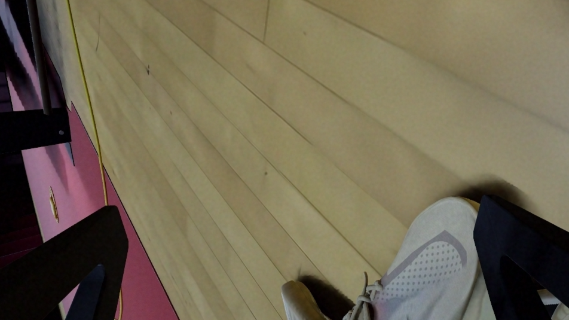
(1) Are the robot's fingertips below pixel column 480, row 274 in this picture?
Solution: No.
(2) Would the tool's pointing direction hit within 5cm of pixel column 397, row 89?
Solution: No.
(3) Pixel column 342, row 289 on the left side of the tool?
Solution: No.
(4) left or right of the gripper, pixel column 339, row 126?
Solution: Right.
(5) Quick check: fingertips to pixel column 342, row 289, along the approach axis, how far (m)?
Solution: About 0.207m.
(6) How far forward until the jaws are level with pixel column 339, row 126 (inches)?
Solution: About 10.1in.
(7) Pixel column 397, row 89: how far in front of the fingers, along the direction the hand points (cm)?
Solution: About 21.7cm.
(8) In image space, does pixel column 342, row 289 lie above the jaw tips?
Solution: No.
